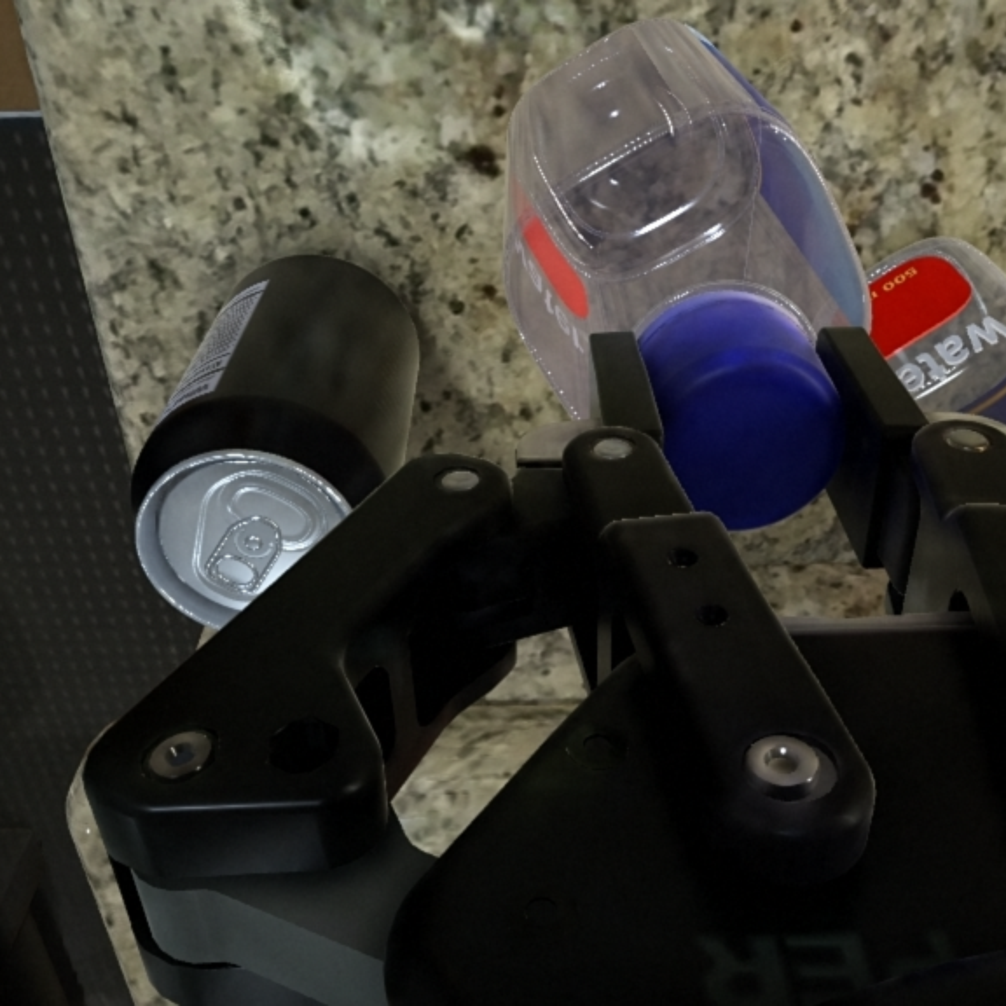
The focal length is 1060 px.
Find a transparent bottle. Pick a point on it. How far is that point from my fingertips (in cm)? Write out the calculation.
Where the fingertips would meet: pixel (716, 384), depth ≈ 17.1 cm
Transparent bottle: pixel (626, 231), depth ≈ 17.6 cm
Forward = object depth - fingertip depth = 17.6 - 17.1 = 0.5 cm
Right of the fingertips ≈ -1.4 cm
Down from the fingertips ≈ -2.6 cm
Distance = √(forward² + right² + down²) = √(0.5² + (-1.4)² + (-2.6)²) = 3.0 cm
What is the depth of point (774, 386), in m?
0.14
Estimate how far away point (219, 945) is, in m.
0.09
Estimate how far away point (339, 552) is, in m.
0.11
